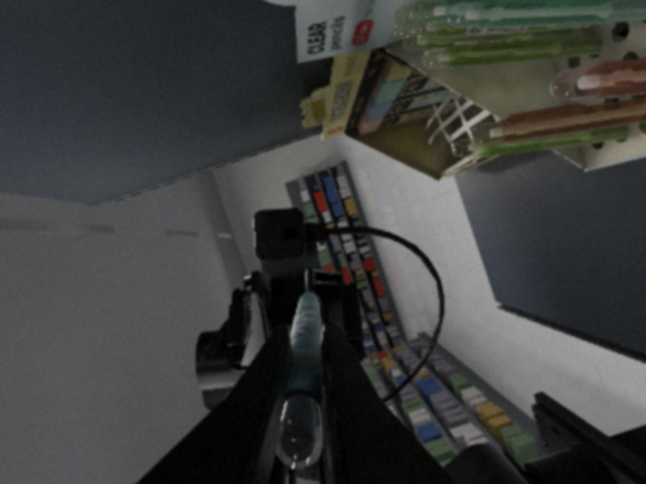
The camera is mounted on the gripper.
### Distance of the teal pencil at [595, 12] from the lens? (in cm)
18.1 centimeters

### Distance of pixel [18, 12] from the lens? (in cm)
16.0 centimeters

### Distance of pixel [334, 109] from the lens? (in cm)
38.5 centimeters

